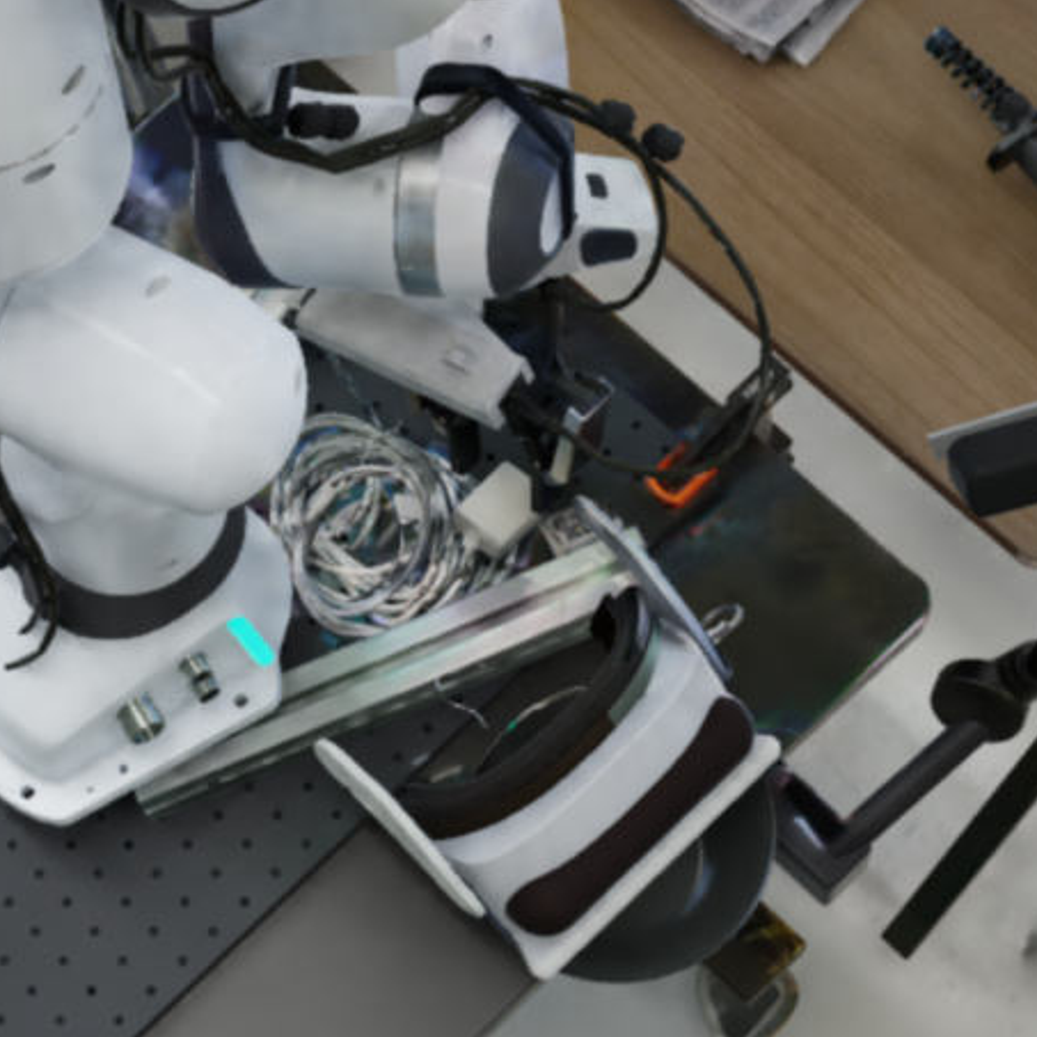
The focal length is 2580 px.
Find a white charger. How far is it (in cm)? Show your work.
Location: (507, 500)
Endpoints: (477, 487), (525, 535)
Apparent size = √((525 − 477)² + (535 − 487)²) = 68 px
True size ≈ 4.0 cm
Distance = focal length × true size / apparent size = 2580 × 4.0 / 68 = 151.8 cm
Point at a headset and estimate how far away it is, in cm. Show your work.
Location: (603, 809)
Endpoints: (424, 869), (693, 614)
Apparent size = √((693 − 424)² + (869 − 614)²) = 371 px
True size ≈ 20.5 cm
Distance = focal length × true size / apparent size = 2580 × 20.5 / 371 = 142.6 cm
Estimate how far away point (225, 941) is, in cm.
150.2
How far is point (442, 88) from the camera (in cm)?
124.4
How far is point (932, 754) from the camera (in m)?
1.452
